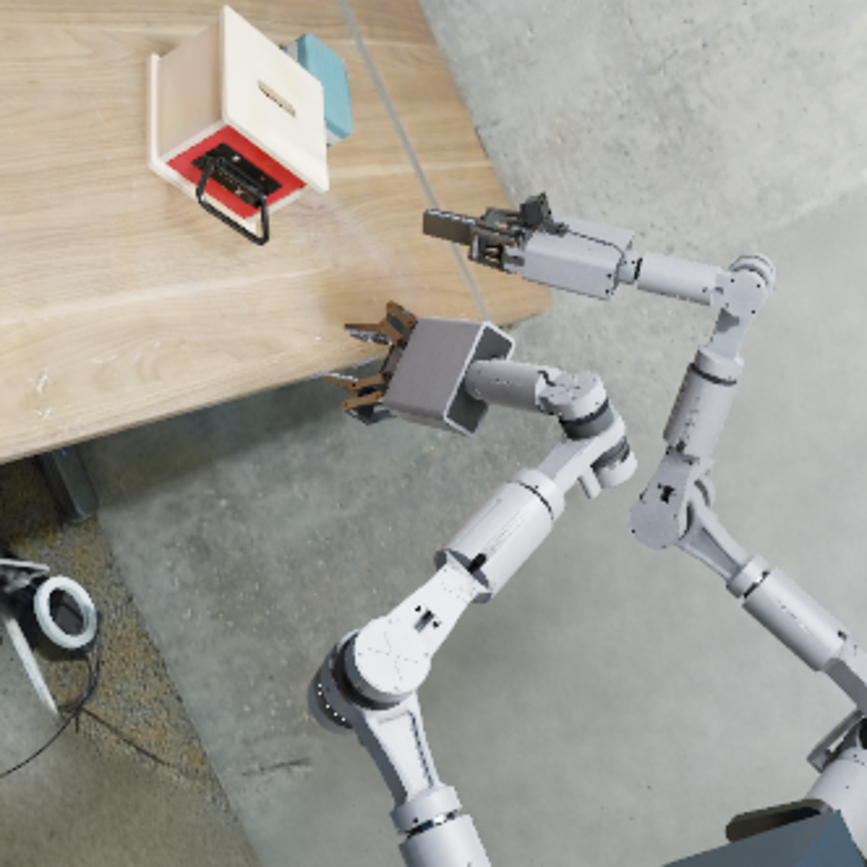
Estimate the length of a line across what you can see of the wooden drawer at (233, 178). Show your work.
True span: about 8.6 cm
Edges: (209, 212), (258, 146)
Span in the image = sqrt((258 - 209)^2 + (212 - 146)^2) = 82 px
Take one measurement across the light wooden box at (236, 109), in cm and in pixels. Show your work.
True span: about 18.5 cm
Edges: (146, 109), (323, 109)
Span in the image = 323 - 146 = 177 px
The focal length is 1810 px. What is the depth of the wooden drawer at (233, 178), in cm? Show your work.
Distance = focal length * true span / span in the image = 1810 * 8.6 / 82 = 189.8 cm
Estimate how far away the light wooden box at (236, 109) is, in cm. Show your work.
Distance = focal length * true span / span in the image = 1810 * 18.5 / 177 = 189.2 cm
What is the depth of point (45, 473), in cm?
279.7
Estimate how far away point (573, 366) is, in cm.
253.3
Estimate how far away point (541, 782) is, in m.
2.702
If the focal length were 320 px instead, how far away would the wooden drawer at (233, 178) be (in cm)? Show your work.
Distance = focal length * true span / span in the image = 320 * 8.6 / 82 = 33.6 cm
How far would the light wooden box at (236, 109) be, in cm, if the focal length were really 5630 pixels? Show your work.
Distance = focal length * true span / span in the image = 5630 * 18.5 / 177 = 588.4 cm
